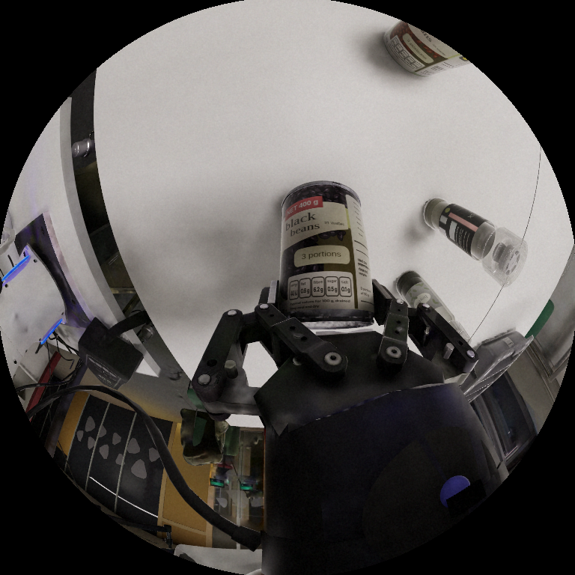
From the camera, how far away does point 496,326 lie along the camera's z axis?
36.9cm

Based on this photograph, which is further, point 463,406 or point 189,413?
point 189,413

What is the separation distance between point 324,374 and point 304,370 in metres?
0.012

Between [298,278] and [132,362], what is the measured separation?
0.380 metres

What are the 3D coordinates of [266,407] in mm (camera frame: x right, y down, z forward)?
(-7, 42, 61)

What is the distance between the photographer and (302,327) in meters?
0.091

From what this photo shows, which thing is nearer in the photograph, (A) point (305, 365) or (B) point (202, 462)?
(A) point (305, 365)

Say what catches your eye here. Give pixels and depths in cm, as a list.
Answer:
- black case [115, 358]: 26.0 cm
- can [332, 283]: 11.8 cm

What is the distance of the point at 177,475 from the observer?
0.143ft

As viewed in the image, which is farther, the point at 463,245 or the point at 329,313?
the point at 463,245

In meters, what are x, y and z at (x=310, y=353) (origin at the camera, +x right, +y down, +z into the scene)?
(0.009, 0.025, 0.073)

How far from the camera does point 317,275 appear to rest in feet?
0.398

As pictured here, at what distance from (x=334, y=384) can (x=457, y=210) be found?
21.1 centimetres

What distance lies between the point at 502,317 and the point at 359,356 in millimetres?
670

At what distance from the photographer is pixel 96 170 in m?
0.330

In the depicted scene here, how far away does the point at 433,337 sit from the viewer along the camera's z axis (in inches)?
3.68

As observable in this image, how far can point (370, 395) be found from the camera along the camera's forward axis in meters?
0.061

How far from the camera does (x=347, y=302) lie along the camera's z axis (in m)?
0.115
